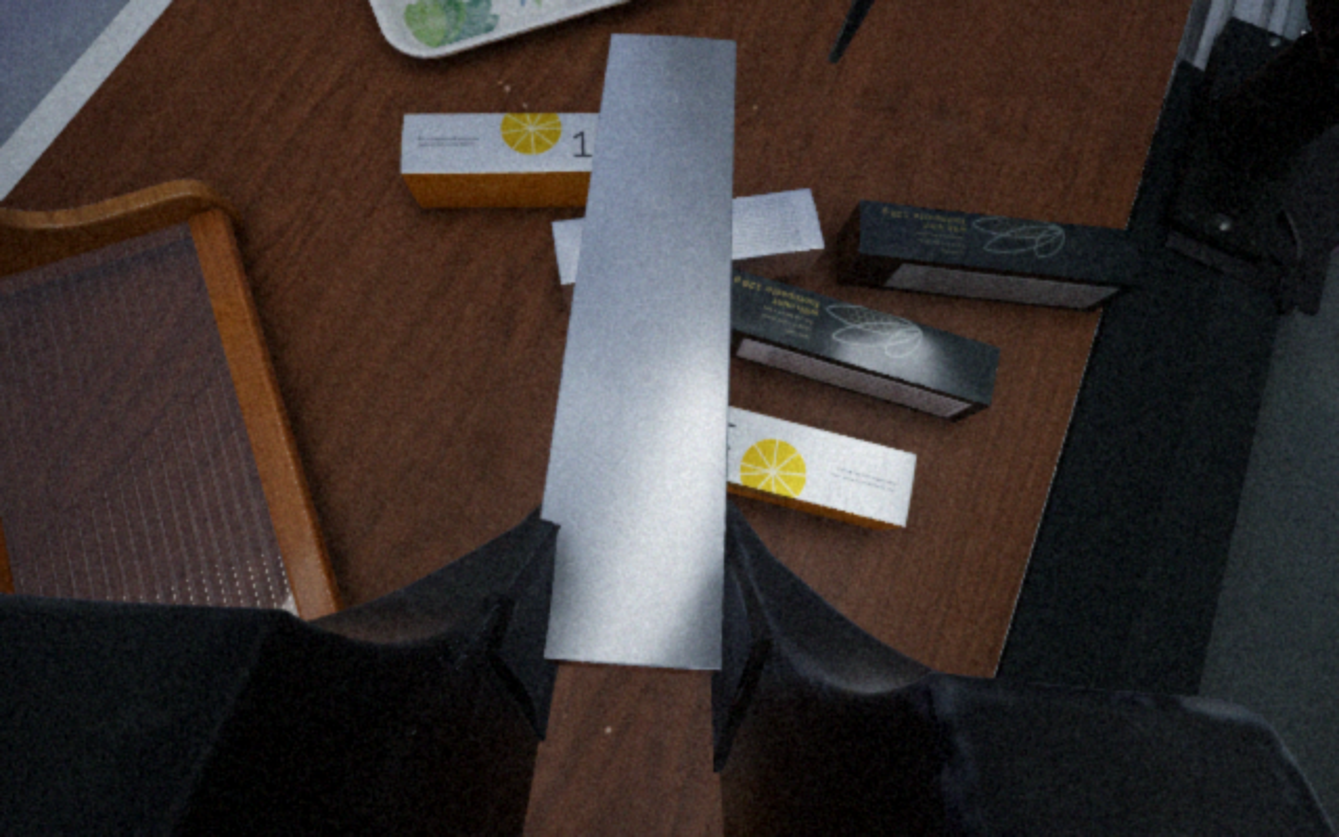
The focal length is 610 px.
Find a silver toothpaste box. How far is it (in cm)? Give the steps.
Pixel: (664, 329)
Edges: (564, 352), (729, 356)
Size in pixels = √((729 - 564)² + (356 - 352)²) = 165 px
Actual size ≈ 3.6 cm
Depth = focal length · actual size / size in pixels = 610 · 3.6 / 165 = 13.3 cm
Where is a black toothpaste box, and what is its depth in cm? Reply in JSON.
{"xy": [804, 331], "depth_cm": 35.8}
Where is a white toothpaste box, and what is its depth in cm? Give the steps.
Pixel: (785, 478)
Edges: (805, 511), (826, 431)
Size in pixels = √((826 - 805)² + (511 - 431)²) = 83 px
Actual size ≈ 5.0 cm
Depth = focal length · actual size / size in pixels = 610 · 5.0 / 83 = 36.7 cm
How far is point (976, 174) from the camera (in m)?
0.445
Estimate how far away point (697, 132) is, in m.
0.158
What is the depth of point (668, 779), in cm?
33.9
